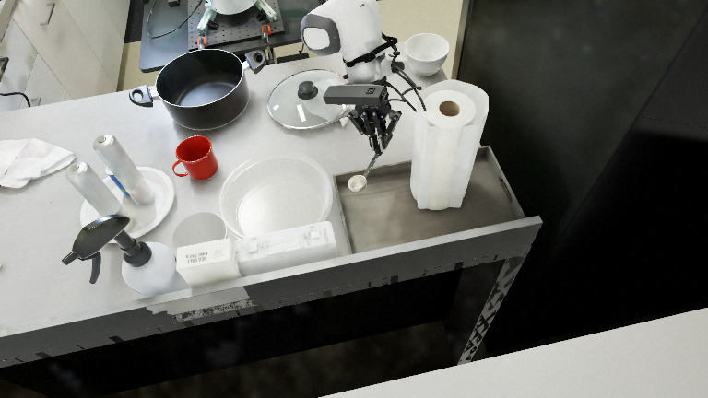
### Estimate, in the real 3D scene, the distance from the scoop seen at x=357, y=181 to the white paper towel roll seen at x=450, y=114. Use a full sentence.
The 3D distance between the scoop seen at x=357, y=181 and the white paper towel roll seen at x=450, y=114 comes to 0.25 m.

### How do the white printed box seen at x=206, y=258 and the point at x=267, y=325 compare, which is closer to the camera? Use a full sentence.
The white printed box seen at x=206, y=258 and the point at x=267, y=325 differ in depth, and the closer of them is the white printed box seen at x=206, y=258.

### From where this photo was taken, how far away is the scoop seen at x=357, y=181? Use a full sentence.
Looking through the camera, the scoop seen at x=357, y=181 is about 1.02 m away.

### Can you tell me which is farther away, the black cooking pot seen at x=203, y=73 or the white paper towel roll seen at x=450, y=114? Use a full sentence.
Given the black cooking pot seen at x=203, y=73 and the white paper towel roll seen at x=450, y=114, the farther one from the lens is the black cooking pot.

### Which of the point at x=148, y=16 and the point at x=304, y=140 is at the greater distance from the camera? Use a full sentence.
Comparing the point at x=304, y=140 and the point at x=148, y=16, the more distant object is the point at x=148, y=16.

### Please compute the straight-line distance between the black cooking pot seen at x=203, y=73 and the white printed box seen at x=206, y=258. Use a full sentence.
The white printed box seen at x=206, y=258 lies at a distance from the black cooking pot seen at x=203, y=73 of about 0.75 m.

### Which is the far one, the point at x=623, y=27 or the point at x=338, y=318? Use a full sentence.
Seen from the camera, of the point at x=623, y=27 and the point at x=338, y=318 the further one is the point at x=338, y=318.

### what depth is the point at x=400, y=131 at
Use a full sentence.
The point at x=400, y=131 has a depth from the camera of 1.24 m.

